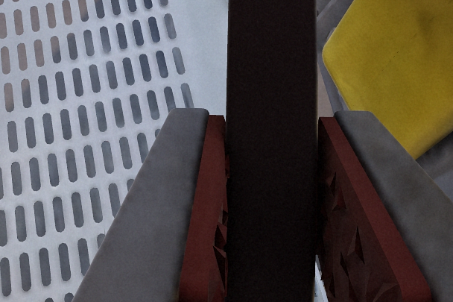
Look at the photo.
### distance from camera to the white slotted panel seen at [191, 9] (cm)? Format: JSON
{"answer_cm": 33.8}

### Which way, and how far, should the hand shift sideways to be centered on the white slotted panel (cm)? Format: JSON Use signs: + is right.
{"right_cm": -3.4}

